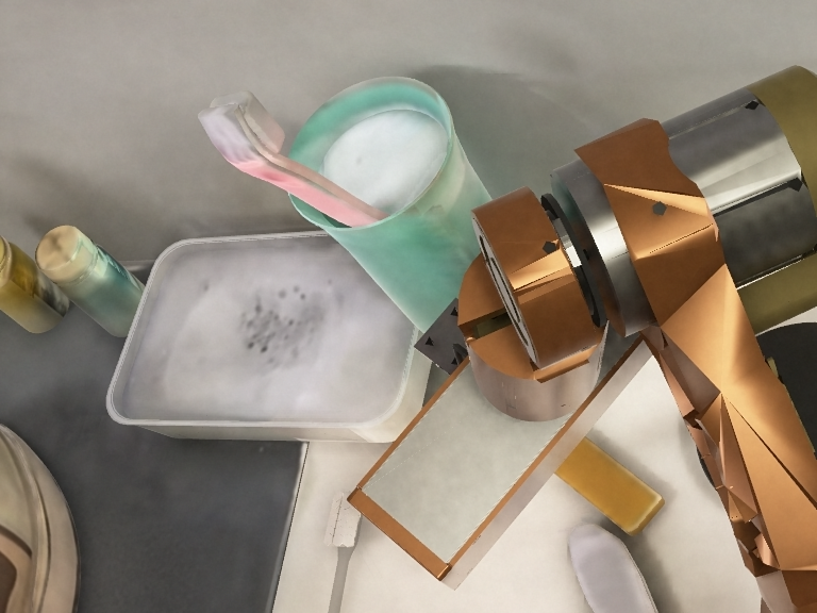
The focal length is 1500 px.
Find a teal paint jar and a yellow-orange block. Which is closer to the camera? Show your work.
Teal paint jar: pixel (104, 290), depth ≈ 85.2 cm
Yellow-orange block: pixel (636, 512), depth ≈ 69.9 cm
Compare the depths: 69.9 < 85.2
Closer to the camera: yellow-orange block
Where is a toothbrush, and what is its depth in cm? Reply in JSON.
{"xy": [338, 530], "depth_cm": 74.8}
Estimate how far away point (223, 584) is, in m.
0.777
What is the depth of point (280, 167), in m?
0.570
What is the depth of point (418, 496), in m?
0.521
